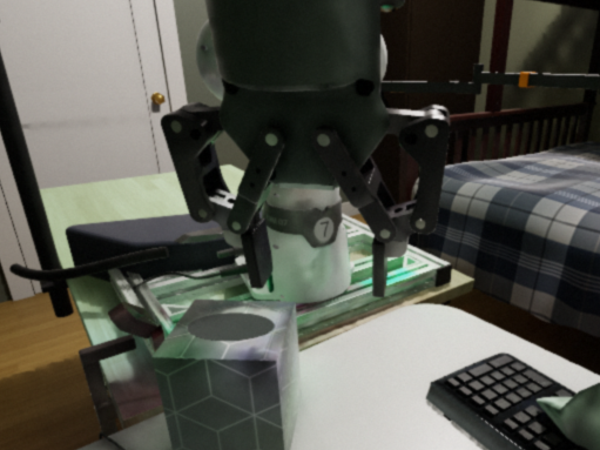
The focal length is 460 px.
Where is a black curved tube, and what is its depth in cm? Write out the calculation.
Pixel: (66, 271)
Edges: (15, 274), (168, 257)
Span in the image = √((168 - 15)² + (274 - 257)²) = 154 px
Real span ≈ 26.5 cm
Distance from the camera = focal length · real span / span in the image = 460 · 26.5 / 154 = 79.2 cm
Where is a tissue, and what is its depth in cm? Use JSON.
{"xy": [584, 416], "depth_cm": 45.9}
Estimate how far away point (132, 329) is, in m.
0.564
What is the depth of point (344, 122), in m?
0.215
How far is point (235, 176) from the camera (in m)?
1.542
